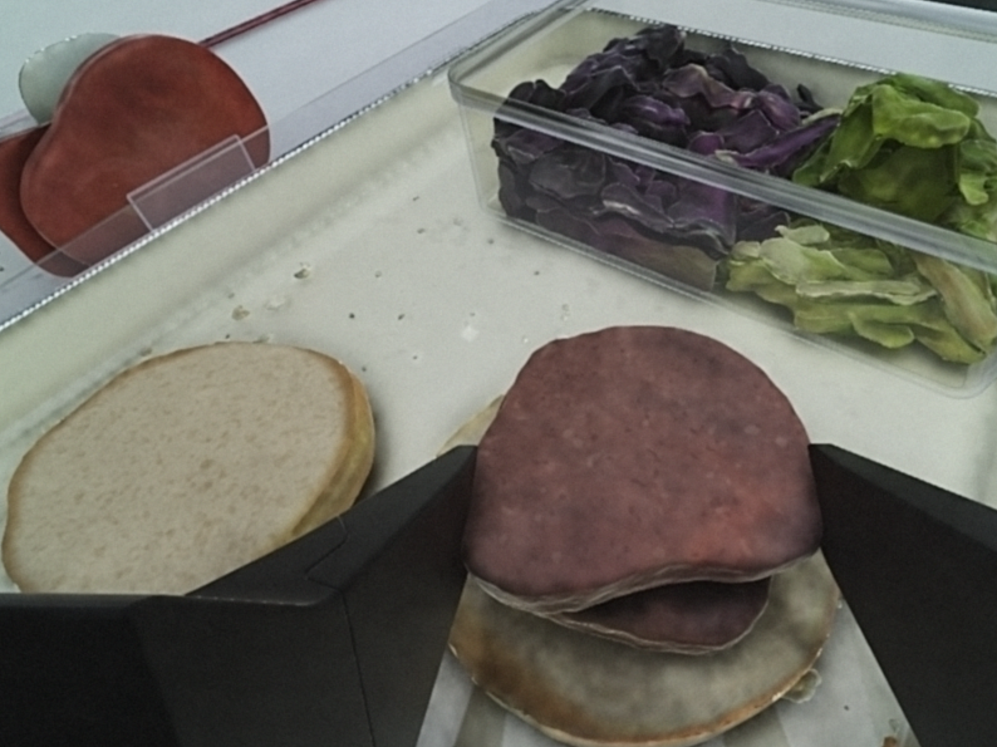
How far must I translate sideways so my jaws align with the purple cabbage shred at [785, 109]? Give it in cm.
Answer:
6.8 to the right
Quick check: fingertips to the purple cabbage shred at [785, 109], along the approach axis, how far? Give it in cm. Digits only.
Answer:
15.2
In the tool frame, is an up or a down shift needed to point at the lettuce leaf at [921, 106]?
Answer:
up
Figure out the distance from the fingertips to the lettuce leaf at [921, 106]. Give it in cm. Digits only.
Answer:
14.0
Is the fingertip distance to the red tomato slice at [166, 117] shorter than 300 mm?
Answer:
yes
